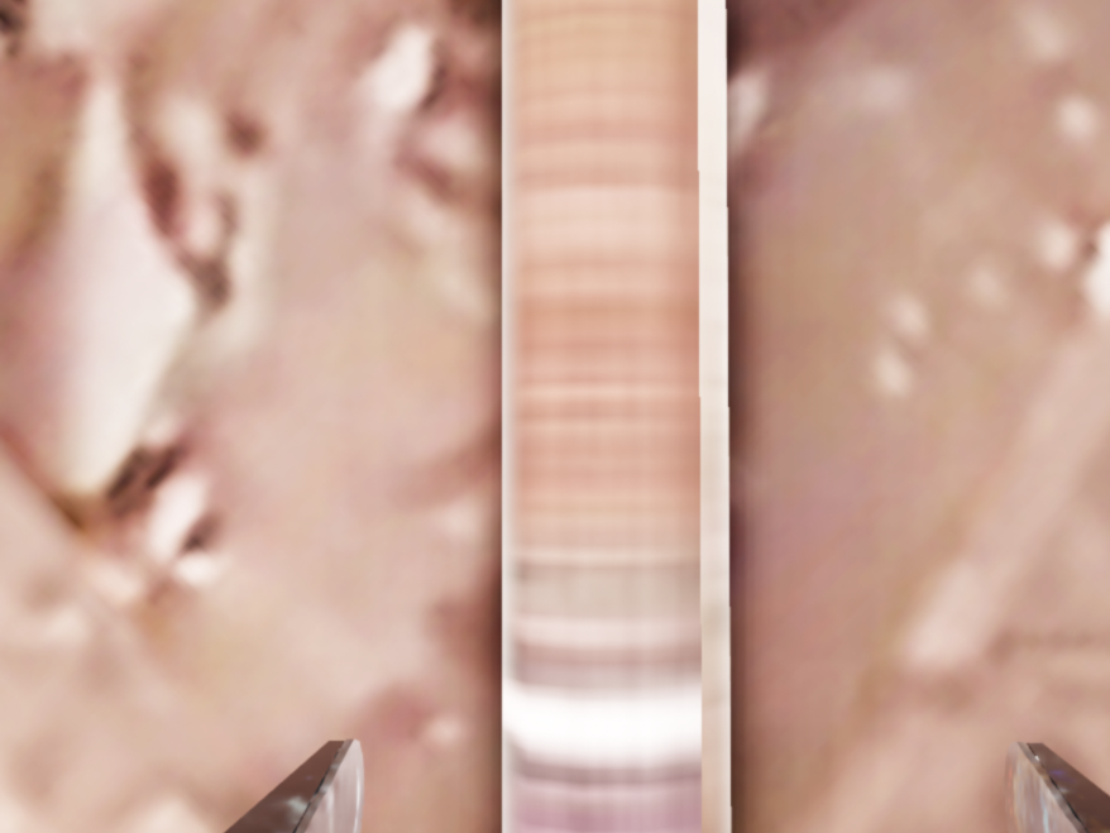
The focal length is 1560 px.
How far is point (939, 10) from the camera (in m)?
0.16
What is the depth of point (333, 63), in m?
0.16
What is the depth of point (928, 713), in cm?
16.0
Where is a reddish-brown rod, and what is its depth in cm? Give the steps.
Pixel: (637, 310)
Opposite edges: (502, 375), (728, 375)
Size in the image = 728 − 502 = 226 px
True size ≈ 2.1 cm
Distance from the camera = focal length × true size ÷ size in the image = 1560 × 2.1 ÷ 226 = 14.5 cm
